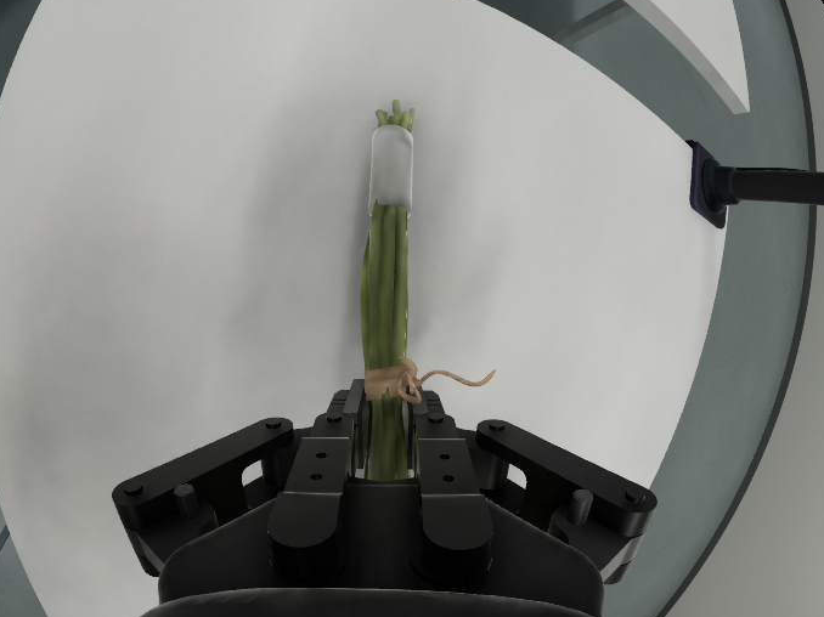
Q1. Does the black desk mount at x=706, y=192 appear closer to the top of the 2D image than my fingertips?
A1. Yes.

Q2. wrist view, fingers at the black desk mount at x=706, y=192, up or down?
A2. In the picture, up.

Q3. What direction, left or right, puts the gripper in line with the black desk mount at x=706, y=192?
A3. Easy: right.

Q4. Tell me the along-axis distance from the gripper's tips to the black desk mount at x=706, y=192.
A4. Around 0.119 metres to go.

